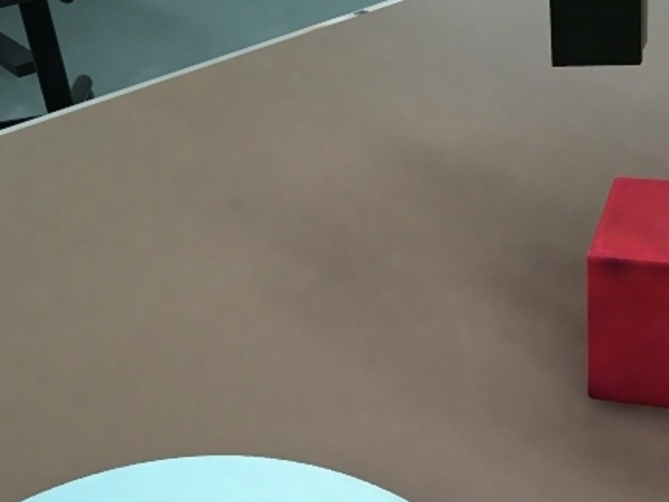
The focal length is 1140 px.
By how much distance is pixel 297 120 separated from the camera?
540mm

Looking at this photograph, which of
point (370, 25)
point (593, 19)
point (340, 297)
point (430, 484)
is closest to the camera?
point (593, 19)

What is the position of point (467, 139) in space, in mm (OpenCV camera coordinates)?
(59, -49, 501)

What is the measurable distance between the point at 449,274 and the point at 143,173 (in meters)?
0.17

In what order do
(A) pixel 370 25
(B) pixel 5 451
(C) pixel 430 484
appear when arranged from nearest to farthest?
(C) pixel 430 484, (B) pixel 5 451, (A) pixel 370 25

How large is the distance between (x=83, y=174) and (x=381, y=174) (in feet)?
0.45

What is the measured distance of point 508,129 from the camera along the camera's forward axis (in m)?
0.50

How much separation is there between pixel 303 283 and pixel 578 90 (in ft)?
0.64

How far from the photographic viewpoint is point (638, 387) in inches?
12.83

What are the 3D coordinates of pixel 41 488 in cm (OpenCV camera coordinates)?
(-8.5, 6.9, 33.2)

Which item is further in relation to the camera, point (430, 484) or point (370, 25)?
point (370, 25)

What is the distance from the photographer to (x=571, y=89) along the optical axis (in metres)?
0.53

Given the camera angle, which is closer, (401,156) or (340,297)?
(340,297)

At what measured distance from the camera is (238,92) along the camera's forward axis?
0.58 m

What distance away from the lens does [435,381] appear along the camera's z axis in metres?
0.35

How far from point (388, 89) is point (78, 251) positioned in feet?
0.60

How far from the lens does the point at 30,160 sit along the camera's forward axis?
535 millimetres

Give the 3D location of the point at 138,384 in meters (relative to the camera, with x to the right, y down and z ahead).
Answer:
(-0.063, 0.043, 0.371)

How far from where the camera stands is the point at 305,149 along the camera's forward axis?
1.675 feet

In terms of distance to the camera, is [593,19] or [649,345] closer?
[593,19]

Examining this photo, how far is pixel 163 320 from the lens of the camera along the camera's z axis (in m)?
0.40

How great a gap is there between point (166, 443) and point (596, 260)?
0.453ft

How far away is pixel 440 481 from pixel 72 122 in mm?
328
